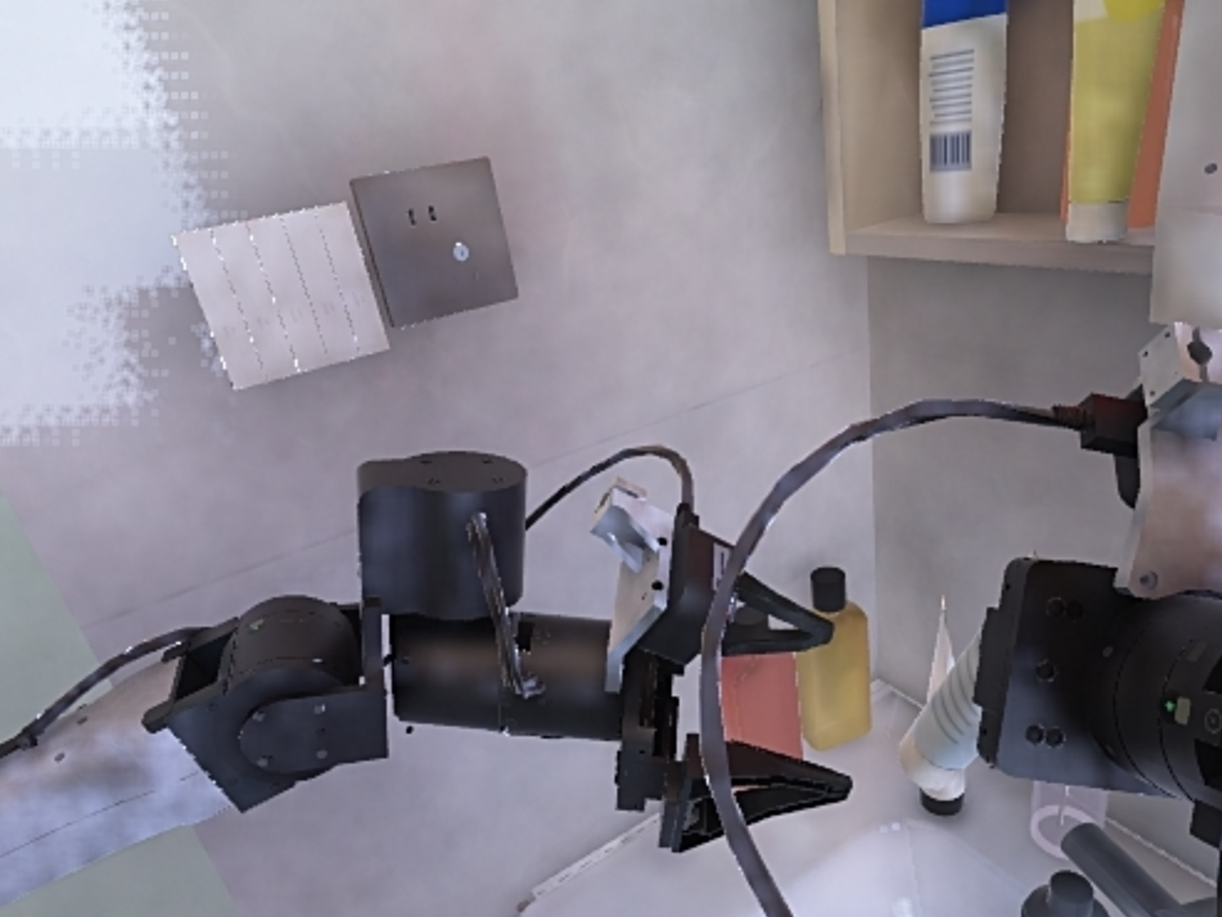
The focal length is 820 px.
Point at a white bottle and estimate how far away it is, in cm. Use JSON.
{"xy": [972, 83], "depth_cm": 52.2}
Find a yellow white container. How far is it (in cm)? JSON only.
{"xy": [1126, 43], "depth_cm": 40.6}
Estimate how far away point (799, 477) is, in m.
0.23
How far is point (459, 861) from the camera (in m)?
0.68
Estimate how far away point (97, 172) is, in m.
0.41
